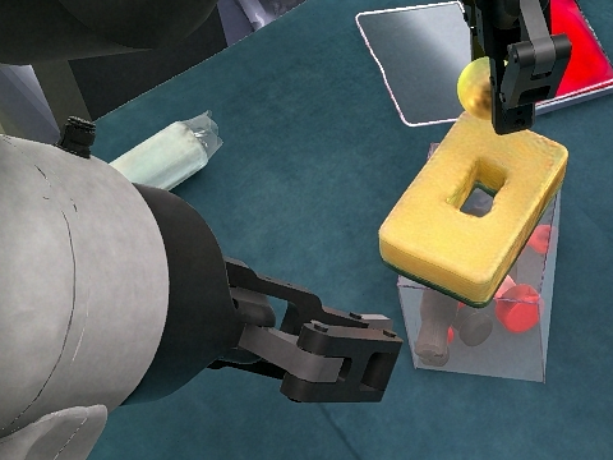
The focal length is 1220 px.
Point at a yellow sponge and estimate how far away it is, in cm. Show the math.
Pixel: (441, 239)
Endpoints: (419, 172), (528, 238)
Size in the image = sqrt((528 - 419)^2 + (238 - 172)^2) = 127 px
True size ≈ 7.2 cm
Distance from the camera = focal length * true size / size in the image = 1220 * 7.2 / 127 = 69.2 cm
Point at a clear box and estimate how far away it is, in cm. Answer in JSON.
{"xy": [494, 332], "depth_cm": 70.3}
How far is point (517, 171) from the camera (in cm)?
69.2
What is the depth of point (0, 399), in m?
0.310
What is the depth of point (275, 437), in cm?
72.6
